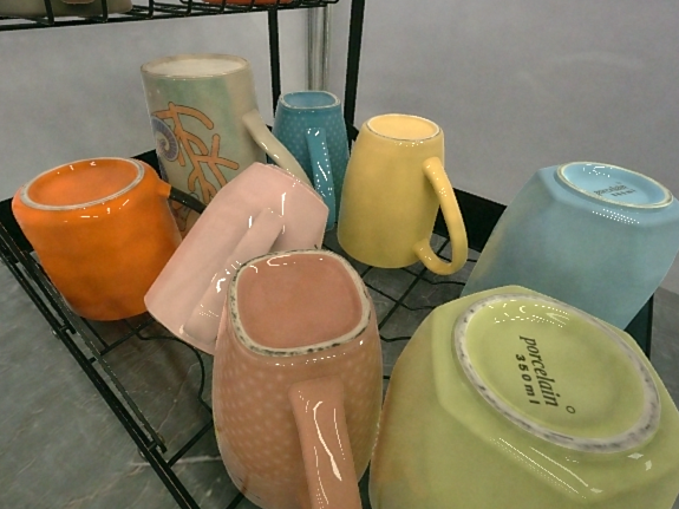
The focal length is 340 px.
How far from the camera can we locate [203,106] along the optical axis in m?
0.21

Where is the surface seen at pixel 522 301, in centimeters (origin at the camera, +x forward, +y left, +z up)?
(11.3, -5.7, -1.5)

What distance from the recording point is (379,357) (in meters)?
0.13

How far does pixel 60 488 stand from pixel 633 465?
0.813 ft

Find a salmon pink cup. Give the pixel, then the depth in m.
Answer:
(274,448), 0.119 m

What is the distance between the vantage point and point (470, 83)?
1.333 feet

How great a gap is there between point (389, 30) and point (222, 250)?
40.8 cm

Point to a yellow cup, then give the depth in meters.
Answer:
(395,224), 0.257 meters

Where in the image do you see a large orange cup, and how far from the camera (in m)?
(89,220), 0.178 m

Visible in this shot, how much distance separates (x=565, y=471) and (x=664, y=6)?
1.247ft

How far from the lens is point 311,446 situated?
0.332ft

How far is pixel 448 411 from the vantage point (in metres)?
0.09

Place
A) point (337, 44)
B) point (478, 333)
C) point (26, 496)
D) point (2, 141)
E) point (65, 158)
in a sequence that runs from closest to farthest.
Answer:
point (478, 333) → point (26, 496) → point (2, 141) → point (65, 158) → point (337, 44)

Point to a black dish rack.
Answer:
(11, 233)

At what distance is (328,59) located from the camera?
0.52 metres

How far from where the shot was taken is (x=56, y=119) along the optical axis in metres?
0.33

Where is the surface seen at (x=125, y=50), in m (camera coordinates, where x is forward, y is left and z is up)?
(0.350, 0.238, 0.226)

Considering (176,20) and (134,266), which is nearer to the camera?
(134,266)

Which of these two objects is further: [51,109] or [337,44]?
[337,44]

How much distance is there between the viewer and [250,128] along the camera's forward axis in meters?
0.23

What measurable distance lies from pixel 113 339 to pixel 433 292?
0.26m
